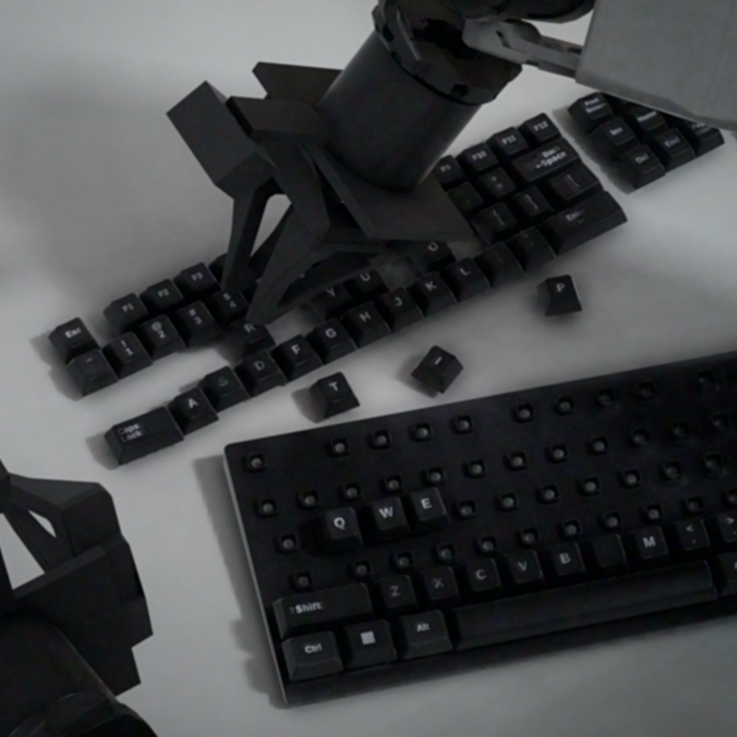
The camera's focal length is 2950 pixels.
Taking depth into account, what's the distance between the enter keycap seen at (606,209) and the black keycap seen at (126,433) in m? Approximately 0.26 m.
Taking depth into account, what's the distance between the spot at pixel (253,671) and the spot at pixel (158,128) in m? Approximately 0.30 m.
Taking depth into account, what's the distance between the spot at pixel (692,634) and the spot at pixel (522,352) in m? Approximately 0.16 m.
